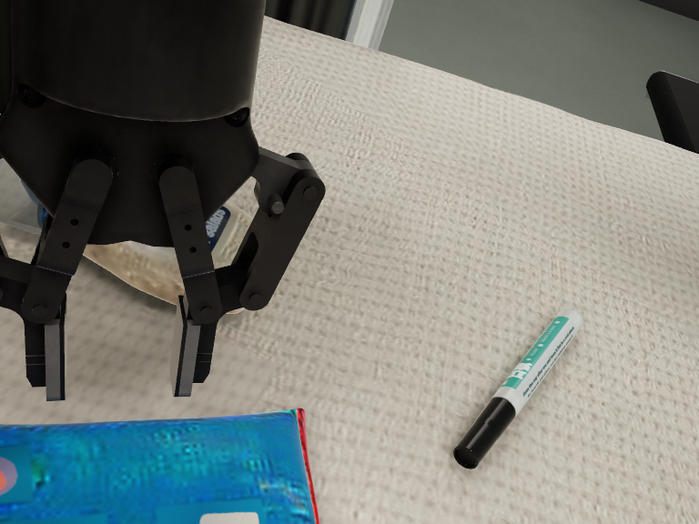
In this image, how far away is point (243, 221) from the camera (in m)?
0.394

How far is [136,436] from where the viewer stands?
0.952 feet

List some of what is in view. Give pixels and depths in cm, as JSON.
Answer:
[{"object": "black marker cap", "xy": [474, 446], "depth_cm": 36.0}]

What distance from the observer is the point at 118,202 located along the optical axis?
0.791ft

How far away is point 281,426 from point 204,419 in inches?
1.41

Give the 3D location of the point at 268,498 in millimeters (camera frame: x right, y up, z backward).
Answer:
(-33, -96, -289)

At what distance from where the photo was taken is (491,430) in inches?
14.59

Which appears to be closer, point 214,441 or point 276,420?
point 214,441

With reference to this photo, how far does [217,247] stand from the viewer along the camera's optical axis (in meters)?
0.373

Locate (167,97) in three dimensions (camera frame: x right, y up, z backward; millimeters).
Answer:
(-52, 47, -203)

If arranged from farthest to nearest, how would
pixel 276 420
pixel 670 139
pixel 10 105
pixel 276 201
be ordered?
1. pixel 670 139
2. pixel 276 420
3. pixel 276 201
4. pixel 10 105

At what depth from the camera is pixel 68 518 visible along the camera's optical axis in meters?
0.260

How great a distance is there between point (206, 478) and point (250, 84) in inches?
6.15

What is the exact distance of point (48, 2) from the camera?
0.191 meters

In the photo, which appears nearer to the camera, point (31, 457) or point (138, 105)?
point (138, 105)

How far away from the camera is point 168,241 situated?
0.255m

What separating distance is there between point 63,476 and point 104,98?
151 millimetres

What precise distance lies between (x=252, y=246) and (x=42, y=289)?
0.260ft
